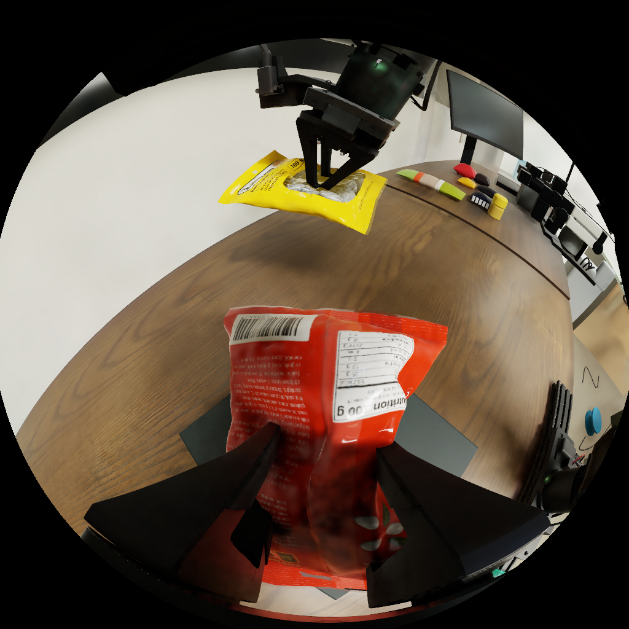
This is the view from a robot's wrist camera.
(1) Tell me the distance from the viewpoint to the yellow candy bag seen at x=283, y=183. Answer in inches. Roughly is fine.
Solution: 7 inches
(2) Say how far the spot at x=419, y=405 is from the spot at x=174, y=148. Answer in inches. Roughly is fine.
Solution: 22 inches
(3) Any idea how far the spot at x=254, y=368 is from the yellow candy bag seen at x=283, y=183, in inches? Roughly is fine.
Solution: 7 inches
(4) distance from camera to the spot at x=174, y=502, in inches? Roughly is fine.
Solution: 1 inch
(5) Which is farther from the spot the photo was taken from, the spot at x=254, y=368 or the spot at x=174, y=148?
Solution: the spot at x=174, y=148
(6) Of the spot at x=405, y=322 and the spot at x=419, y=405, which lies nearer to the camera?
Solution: the spot at x=405, y=322
